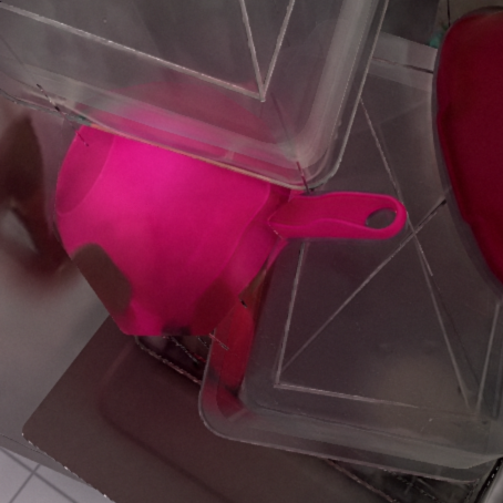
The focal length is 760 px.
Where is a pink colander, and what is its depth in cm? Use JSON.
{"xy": [206, 233], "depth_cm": 45.6}
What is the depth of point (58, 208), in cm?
51.7
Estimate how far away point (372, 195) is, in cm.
46.6
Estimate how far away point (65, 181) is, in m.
0.515
